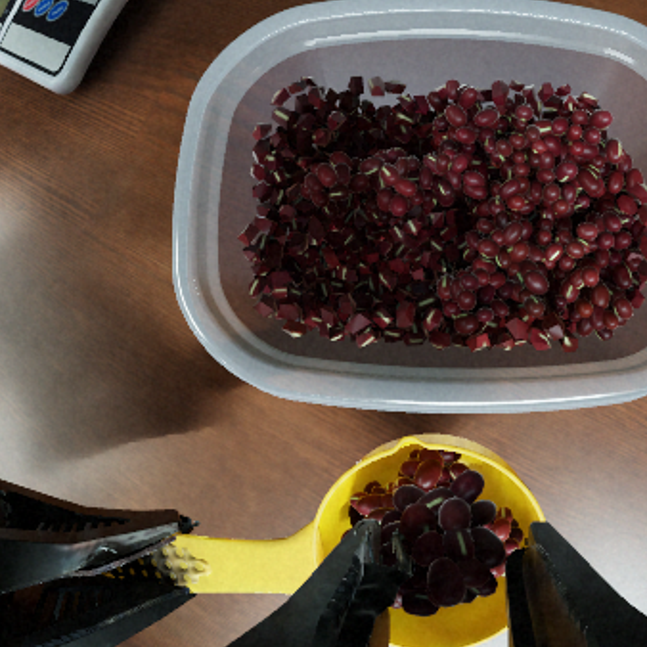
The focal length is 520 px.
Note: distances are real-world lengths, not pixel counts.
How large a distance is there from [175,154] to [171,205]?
0.024 metres

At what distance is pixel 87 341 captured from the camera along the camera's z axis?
0.234 metres

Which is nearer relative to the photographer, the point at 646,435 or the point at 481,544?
the point at 481,544

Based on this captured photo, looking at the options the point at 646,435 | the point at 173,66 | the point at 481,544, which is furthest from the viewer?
the point at 173,66

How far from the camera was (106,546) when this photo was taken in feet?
0.439

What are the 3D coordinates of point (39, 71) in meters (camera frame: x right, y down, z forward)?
(-0.157, -0.129, 0.228)

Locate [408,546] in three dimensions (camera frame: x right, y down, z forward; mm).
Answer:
(14, 40, 87)

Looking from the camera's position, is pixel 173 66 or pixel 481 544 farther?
pixel 173 66

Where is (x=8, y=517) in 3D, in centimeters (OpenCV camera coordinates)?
(-11.3, 6.5, 15.2)

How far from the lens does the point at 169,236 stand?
225 millimetres

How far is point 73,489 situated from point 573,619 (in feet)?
0.821

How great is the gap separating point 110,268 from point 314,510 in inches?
5.59

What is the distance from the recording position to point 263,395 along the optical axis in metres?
0.215

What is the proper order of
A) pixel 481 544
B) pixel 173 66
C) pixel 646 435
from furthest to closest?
pixel 173 66 → pixel 646 435 → pixel 481 544

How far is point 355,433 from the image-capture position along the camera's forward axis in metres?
0.207

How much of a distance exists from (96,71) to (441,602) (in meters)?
0.278

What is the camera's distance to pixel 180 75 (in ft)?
0.741

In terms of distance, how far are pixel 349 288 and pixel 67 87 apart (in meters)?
0.189

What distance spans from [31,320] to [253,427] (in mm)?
132

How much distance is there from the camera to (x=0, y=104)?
0.828ft

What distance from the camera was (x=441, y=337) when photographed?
0.158 meters

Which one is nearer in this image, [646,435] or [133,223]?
[646,435]

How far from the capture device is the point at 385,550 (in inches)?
3.28
